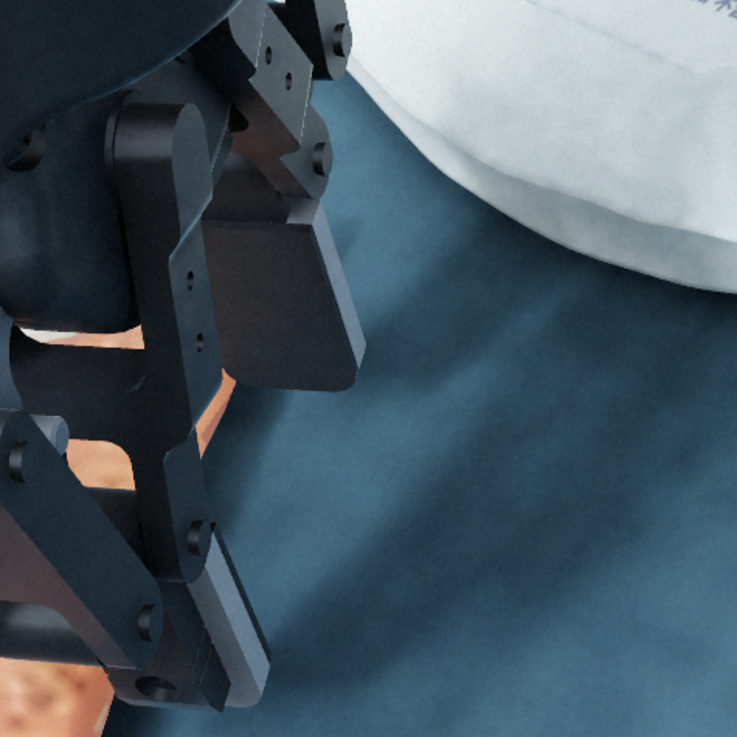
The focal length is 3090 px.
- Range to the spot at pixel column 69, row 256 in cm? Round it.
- 37 centimetres.
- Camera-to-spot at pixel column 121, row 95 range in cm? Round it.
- 38 centimetres.
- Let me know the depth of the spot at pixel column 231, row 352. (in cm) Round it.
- 48 centimetres.
